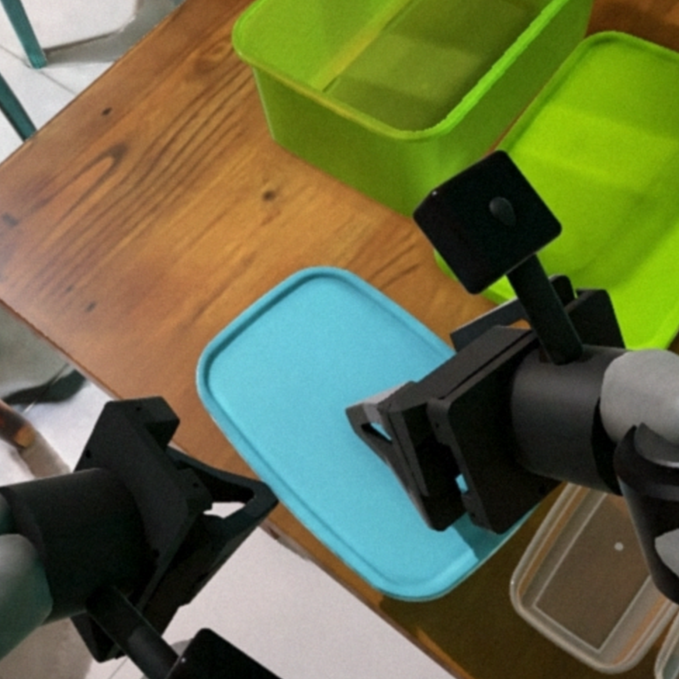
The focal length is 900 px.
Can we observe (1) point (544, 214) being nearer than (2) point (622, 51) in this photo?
Yes

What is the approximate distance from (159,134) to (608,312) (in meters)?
0.388

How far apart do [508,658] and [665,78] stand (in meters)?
0.406

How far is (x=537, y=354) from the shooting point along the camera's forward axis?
0.371 metres

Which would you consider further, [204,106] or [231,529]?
[204,106]

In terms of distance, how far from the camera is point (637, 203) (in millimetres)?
587

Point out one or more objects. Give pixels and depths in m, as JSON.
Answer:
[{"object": "green plastic container", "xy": [363, 17], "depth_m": 0.678}]

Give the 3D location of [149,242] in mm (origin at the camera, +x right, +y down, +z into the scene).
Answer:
(-130, -67, 618)

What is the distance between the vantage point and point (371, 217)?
61.1 centimetres

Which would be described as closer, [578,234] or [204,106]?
[578,234]

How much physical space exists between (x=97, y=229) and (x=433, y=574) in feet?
1.132

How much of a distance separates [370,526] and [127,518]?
0.136 meters

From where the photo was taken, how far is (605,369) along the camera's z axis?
341 millimetres

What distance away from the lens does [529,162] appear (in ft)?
2.000

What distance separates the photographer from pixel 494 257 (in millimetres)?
337

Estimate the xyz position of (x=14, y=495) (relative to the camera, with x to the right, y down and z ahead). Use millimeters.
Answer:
(-124, 60, 340)

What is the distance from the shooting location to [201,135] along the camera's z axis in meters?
0.658

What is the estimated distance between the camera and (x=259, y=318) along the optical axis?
508 mm
